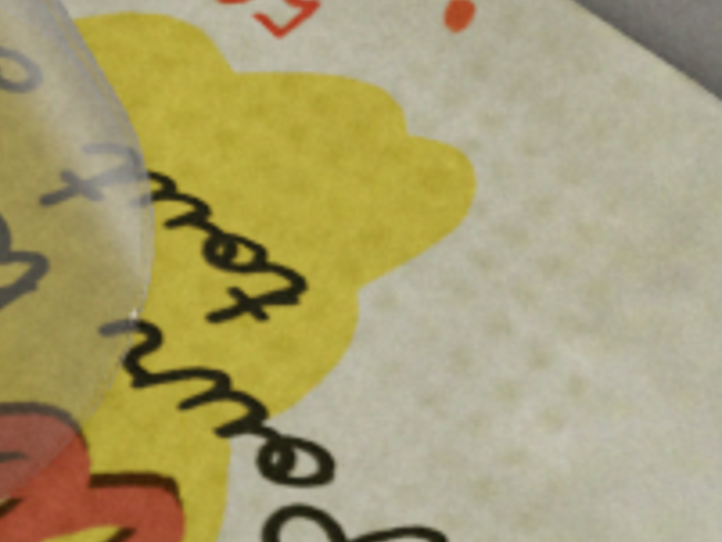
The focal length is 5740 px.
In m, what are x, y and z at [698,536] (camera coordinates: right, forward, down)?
(0.063, 1.076, 0.050)

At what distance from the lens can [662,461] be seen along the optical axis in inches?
42.67

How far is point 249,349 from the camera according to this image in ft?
3.64

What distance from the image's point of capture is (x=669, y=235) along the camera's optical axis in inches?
43.49

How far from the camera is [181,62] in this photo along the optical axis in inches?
44.88

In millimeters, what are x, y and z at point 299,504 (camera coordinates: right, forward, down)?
(-12, 1094, 45)

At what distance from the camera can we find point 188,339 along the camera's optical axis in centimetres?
111.4

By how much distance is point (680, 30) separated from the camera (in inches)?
44.43

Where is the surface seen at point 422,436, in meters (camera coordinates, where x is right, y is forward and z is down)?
(0.012, 1.096, 0.032)

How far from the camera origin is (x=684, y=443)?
108.5 cm

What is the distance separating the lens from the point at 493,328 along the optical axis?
3.620 feet

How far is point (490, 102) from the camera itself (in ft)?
3.69
